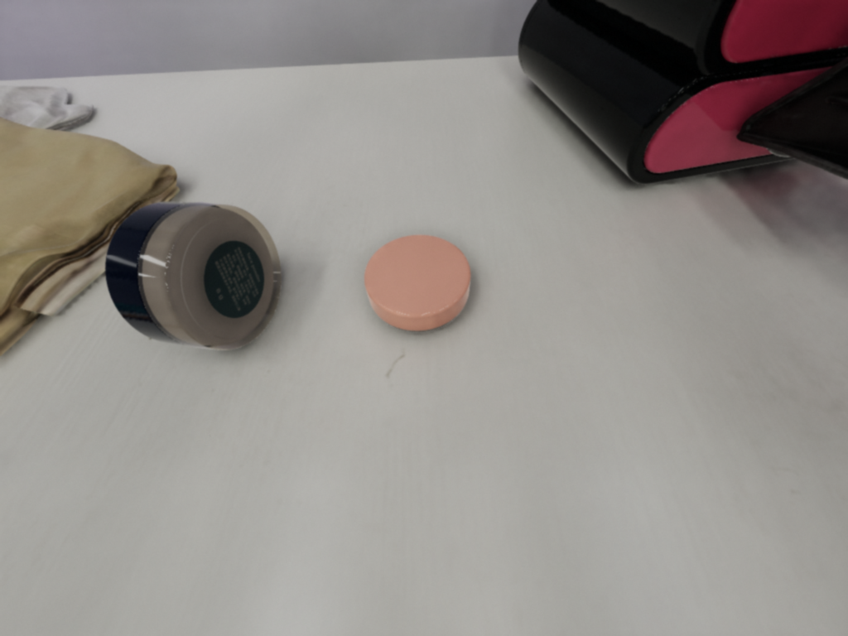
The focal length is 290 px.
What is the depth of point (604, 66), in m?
0.191
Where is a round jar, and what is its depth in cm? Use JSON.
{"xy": [216, 305], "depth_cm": 12.1}
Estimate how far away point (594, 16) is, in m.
0.203
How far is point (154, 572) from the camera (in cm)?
10.3
